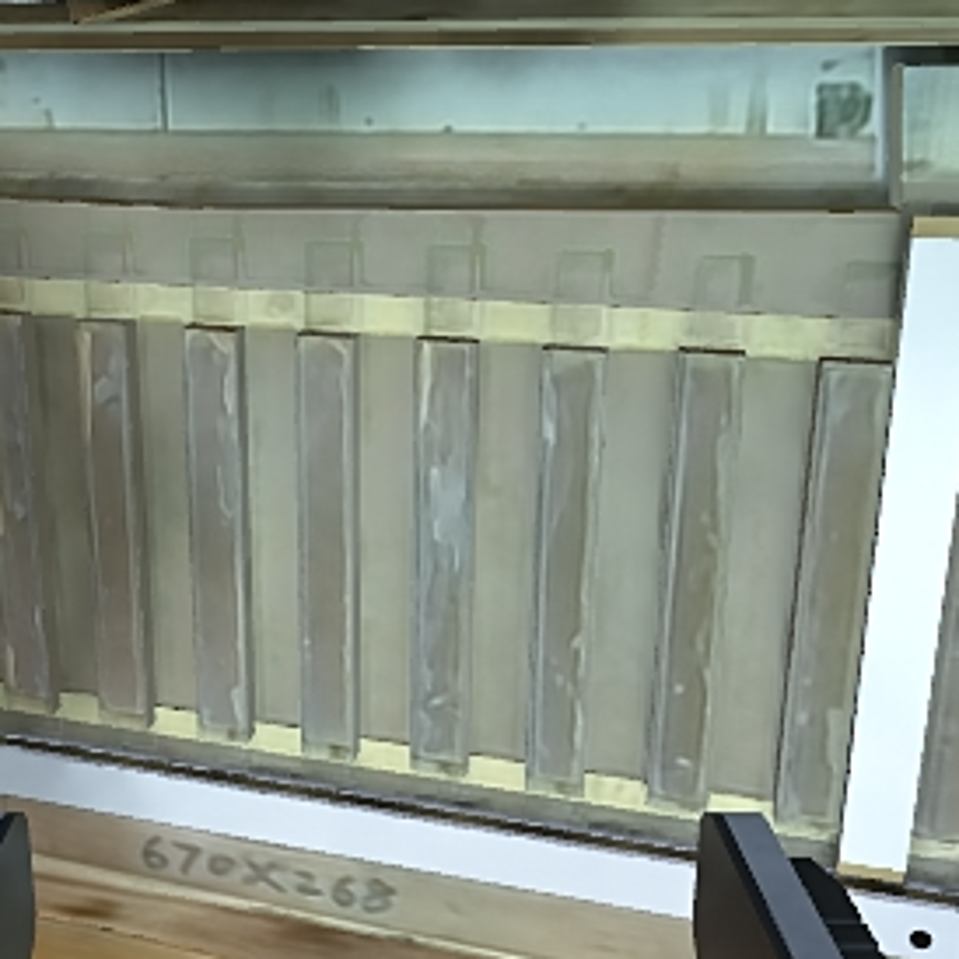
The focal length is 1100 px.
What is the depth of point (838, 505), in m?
0.38
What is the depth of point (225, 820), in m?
0.47
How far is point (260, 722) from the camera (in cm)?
46.7
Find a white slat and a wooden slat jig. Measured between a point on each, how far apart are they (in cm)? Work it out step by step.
White slat: pixel (929, 379), depth ≈ 35.6 cm
Wooden slat jig: pixel (677, 467), depth ≈ 38.6 cm
Offset in the image plane ≈ 7.9 cm
Depth offset = 38.6 − 35.6 = 3.0 cm
Distance = √(offset in the image plane² + depth offset²) = √(7.9² + 3.0²) = 8.5 cm
